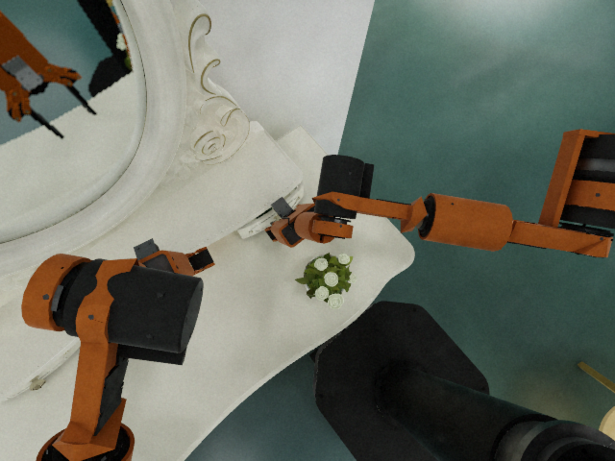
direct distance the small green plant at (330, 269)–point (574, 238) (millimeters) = 375
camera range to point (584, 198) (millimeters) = 360
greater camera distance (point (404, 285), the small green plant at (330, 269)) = point (404, 285)
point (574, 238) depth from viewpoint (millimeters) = 365
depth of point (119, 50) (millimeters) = 382
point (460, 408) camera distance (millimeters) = 548
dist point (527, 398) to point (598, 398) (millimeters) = 318
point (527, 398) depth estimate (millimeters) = 1356
